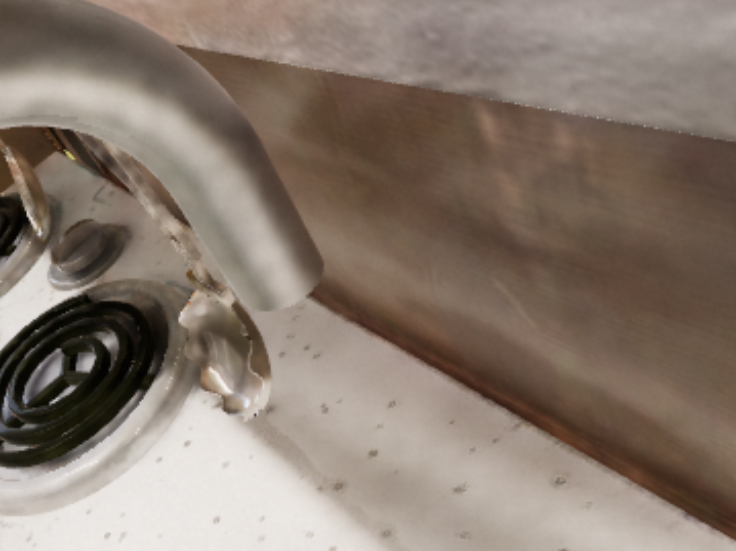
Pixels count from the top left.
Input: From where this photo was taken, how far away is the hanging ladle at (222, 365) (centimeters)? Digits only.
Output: 21
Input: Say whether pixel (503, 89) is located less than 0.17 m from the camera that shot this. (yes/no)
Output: Yes.
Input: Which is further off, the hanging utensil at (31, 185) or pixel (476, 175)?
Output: hanging utensil at (31, 185)
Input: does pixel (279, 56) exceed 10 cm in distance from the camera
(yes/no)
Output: Yes.
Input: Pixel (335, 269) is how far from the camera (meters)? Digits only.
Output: 0.30
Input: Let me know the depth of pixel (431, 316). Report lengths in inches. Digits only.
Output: 10
